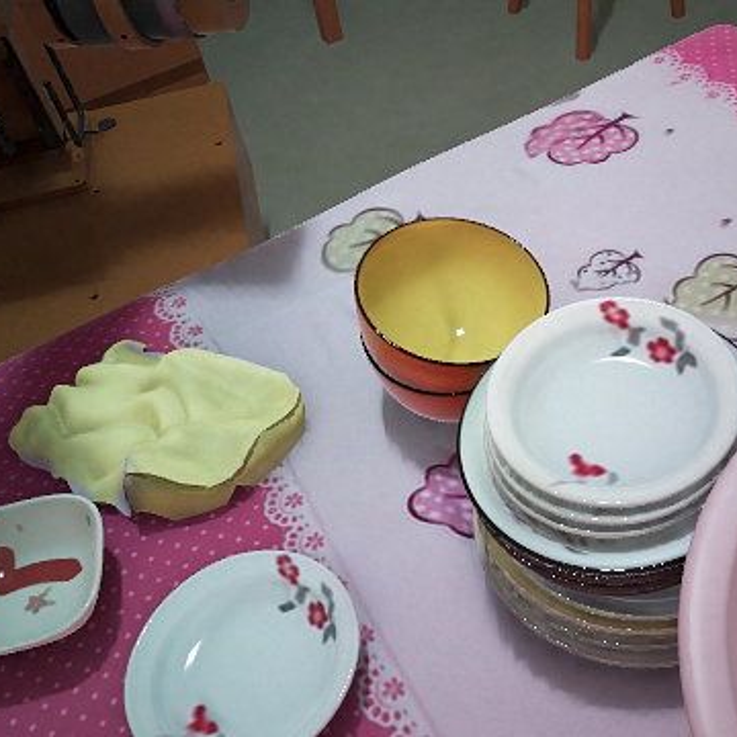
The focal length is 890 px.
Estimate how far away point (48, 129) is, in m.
1.20
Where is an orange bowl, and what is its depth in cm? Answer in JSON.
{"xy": [410, 291], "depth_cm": 64.4}
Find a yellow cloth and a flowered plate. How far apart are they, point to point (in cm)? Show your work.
Yellow cloth: at (187, 404), depth ≈ 63.6 cm
Flowered plate: at (215, 647), depth ≈ 53.7 cm
Offset across the image ≈ 15.0 cm
Depth offset = 63.6 − 53.7 = 9.9 cm
Straight-line distance = √(offset across the image² + depth offset²) = √(15.0² + 9.9²) = 18.0 cm
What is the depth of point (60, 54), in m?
1.75
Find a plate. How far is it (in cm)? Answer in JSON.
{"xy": [547, 631], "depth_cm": 52.1}
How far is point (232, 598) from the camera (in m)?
0.55
